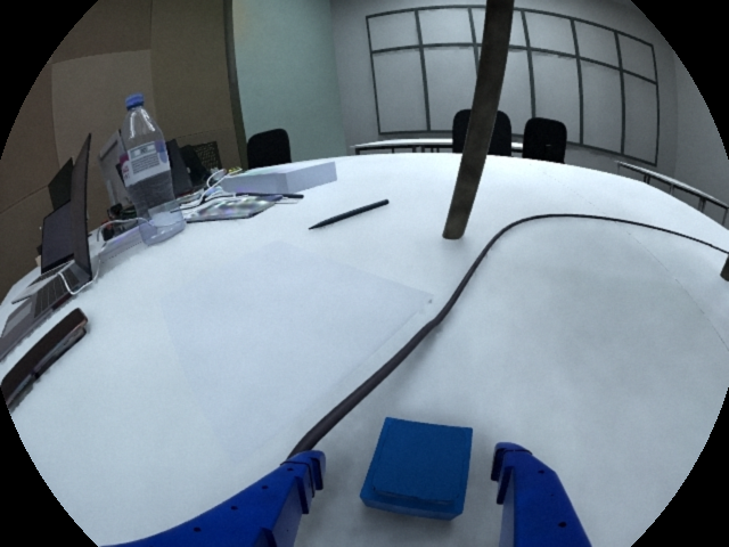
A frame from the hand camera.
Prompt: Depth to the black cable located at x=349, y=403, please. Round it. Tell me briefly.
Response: 0.08 m, roughly.

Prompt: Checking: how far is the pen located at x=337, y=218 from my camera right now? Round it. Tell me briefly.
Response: Around 0.34 m.

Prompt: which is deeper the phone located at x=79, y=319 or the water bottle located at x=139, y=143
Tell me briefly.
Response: The water bottle lies farther out.

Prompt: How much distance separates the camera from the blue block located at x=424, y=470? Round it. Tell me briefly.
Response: The blue block located at x=424, y=470 sits about 0.06 m away.

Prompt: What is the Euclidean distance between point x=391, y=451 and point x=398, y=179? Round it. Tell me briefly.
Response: I get 0.58 m.

